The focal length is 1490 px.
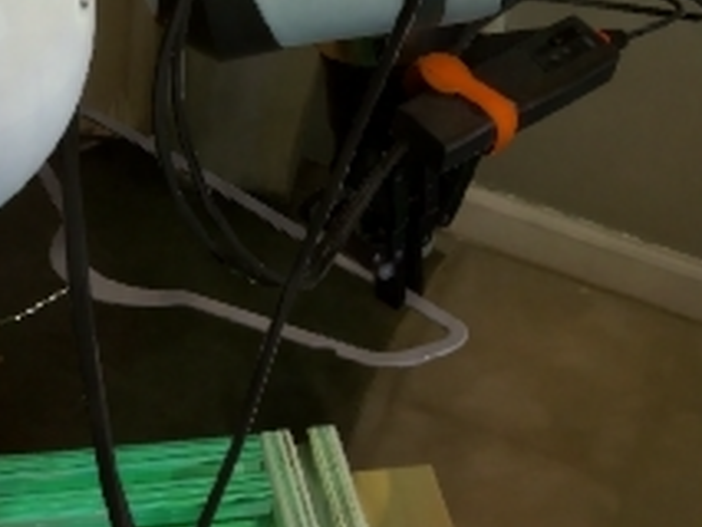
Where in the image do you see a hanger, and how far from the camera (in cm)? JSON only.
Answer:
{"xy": [426, 307], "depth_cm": 90.0}

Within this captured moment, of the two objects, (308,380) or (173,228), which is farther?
(173,228)

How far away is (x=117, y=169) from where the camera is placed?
2022 mm

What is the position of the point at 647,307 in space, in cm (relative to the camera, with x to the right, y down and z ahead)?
(39.4, 5.9, 199.2)

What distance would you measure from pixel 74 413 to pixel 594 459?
620 millimetres

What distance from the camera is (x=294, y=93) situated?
1.869 metres

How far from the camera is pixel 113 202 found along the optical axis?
1.974m

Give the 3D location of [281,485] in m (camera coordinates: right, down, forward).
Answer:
(-0.032, 0.103, 0.685)

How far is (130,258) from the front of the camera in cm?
190.4

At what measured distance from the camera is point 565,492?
1.746 meters

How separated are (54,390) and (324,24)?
1149mm

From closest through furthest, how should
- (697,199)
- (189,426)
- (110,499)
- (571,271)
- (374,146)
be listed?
(110,499), (374,146), (189,426), (697,199), (571,271)

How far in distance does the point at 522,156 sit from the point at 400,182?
111.8cm

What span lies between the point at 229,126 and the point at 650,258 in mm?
579

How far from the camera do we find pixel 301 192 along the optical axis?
2.044 m

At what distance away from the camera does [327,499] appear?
68.5cm

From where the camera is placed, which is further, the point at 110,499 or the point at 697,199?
the point at 697,199

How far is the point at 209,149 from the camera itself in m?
1.944
